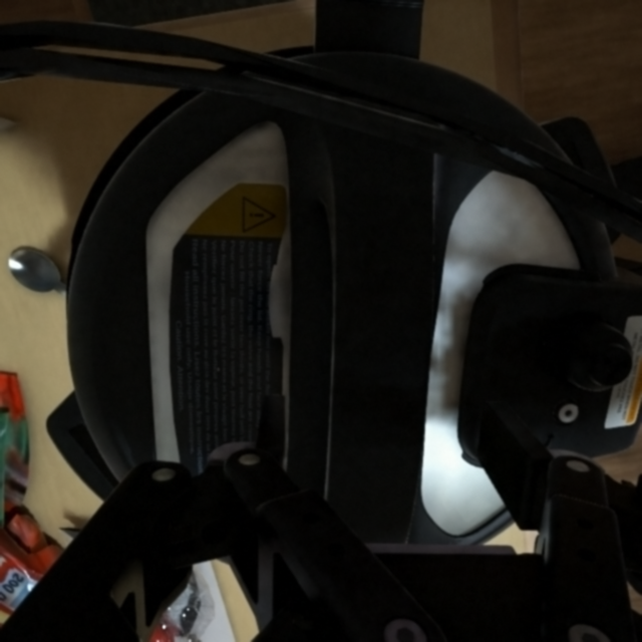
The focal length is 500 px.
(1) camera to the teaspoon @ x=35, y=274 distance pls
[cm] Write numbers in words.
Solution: Forty-seven centimetres.
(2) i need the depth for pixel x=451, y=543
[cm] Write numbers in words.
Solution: Twenty-five centimetres.
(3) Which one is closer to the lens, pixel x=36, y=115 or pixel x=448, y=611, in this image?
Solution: Pixel x=448, y=611.
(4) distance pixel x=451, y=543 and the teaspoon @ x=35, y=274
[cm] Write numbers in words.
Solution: Forty-two centimetres.
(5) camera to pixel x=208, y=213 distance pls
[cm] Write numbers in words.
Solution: Twenty centimetres.
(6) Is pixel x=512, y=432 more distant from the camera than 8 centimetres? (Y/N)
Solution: Y.
